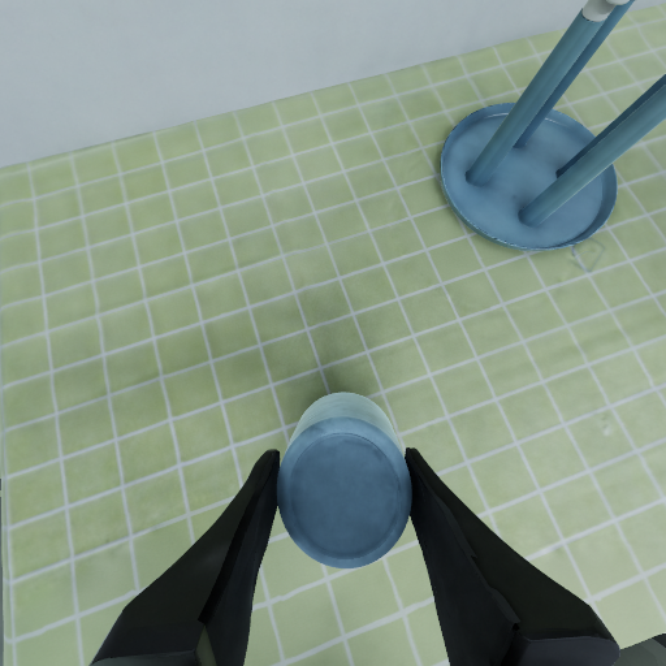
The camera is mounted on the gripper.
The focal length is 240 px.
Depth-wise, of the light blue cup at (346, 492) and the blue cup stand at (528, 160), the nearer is the light blue cup.
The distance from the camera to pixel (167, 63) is 235 mm.
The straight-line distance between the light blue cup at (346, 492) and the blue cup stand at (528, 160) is 374 mm.
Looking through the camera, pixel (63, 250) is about 251 mm away.
